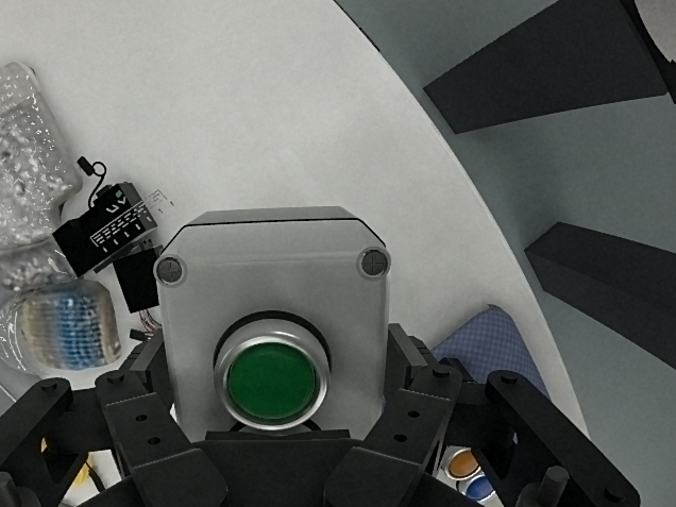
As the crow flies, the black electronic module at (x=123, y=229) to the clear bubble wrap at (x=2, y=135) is 143 mm.
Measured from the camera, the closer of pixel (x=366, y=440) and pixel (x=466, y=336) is pixel (x=366, y=440).
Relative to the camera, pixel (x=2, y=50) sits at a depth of 257 mm.
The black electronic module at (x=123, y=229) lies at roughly 271 mm from the camera.
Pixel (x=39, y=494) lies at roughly 66 mm from the camera.
